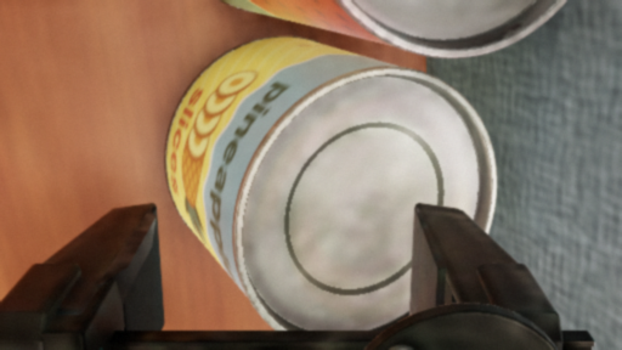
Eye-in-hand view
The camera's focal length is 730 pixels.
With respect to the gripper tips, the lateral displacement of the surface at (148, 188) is 0.039 meters to the left.
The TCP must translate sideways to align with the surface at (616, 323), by 0.078 meters to the right.
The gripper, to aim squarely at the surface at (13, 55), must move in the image up.
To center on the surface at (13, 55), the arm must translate left.
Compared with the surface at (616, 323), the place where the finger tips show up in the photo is higher.
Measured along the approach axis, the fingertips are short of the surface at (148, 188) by 0.043 meters.
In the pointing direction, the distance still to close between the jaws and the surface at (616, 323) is 0.013 meters.
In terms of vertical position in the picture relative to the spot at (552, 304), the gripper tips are further up.
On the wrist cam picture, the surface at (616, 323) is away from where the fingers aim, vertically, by 0.023 meters down.
